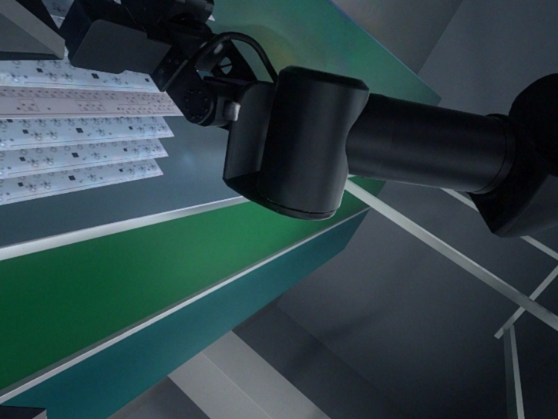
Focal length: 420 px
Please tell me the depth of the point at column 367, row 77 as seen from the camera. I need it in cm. 166.4 cm
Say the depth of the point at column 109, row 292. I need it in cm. 107.3 cm
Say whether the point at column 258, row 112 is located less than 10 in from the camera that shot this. no
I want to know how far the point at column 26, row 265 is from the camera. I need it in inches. 30.6 in
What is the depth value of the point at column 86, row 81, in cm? 48.9 cm
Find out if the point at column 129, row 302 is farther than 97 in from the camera no
